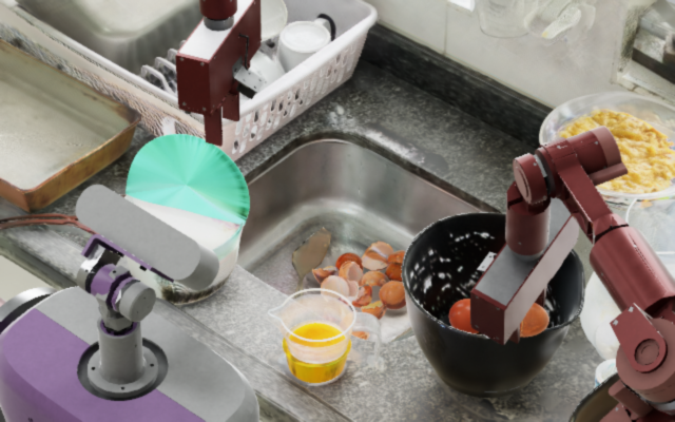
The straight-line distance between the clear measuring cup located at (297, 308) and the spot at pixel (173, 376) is 2 feet.
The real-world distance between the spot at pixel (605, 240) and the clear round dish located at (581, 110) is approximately 2 feet.
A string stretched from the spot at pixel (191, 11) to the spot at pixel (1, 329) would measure 3 feet.
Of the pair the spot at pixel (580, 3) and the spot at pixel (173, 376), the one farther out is the spot at pixel (580, 3).
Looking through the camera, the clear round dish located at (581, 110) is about 8 feet away.
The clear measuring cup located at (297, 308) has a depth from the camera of 8 feet.
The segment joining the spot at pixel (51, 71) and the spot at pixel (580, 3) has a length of 3 feet.
